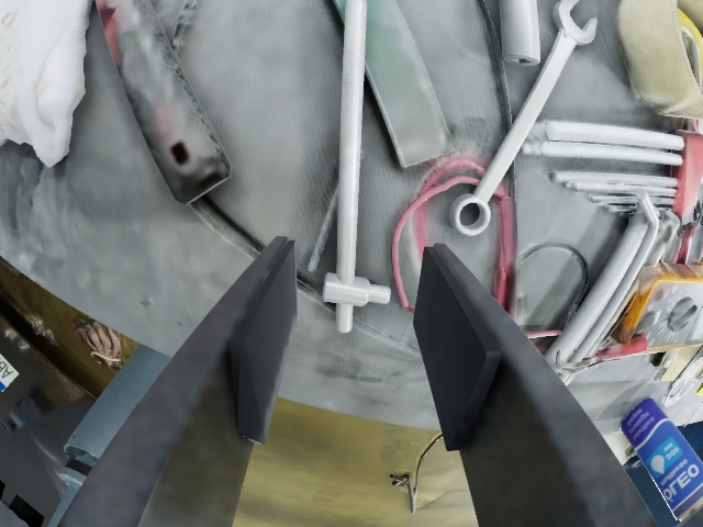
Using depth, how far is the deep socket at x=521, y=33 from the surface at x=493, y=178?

about 2.9 in

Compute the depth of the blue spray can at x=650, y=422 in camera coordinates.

about 7.7 in

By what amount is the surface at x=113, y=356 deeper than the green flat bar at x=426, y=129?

about 41.8 in

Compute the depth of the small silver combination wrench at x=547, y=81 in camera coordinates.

about 4.6 in

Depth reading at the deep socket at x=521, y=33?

about 3.9 in

